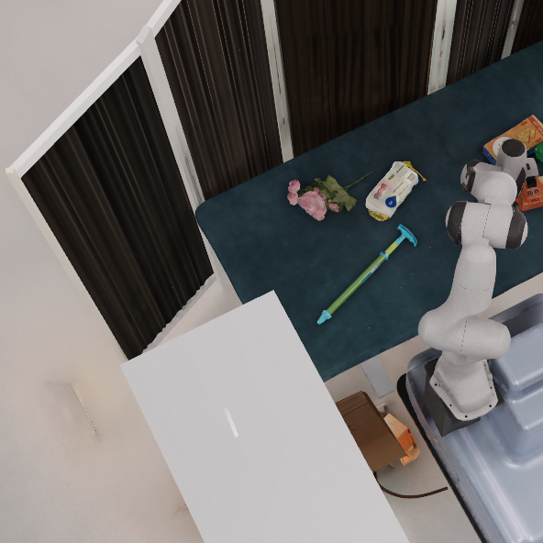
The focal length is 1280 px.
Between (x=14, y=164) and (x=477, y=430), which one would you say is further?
(x=477, y=430)

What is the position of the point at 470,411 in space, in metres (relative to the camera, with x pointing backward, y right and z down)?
(-3.763, 0.593, 0.416)

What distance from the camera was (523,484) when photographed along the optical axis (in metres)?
4.10

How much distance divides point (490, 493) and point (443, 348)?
797 mm

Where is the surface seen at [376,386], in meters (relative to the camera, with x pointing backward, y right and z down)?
(-4.590, 0.379, 0.416)

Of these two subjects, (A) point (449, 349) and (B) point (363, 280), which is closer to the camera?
(A) point (449, 349)

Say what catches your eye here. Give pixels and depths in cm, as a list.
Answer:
- pink artificial flowers (326,193): 406.5 cm

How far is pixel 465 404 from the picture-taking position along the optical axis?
12.223 ft

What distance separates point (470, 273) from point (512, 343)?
575 millimetres

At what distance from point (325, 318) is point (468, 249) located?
2.330ft

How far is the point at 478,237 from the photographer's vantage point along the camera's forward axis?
3.36m

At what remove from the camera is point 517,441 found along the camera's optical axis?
3.97 m

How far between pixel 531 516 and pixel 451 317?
0.97 m

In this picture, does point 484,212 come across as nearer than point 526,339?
Yes

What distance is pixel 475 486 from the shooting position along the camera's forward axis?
13.437 ft

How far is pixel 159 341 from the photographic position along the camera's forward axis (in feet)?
15.26

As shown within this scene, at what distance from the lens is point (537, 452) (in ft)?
13.51

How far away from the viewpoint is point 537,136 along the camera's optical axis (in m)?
4.08
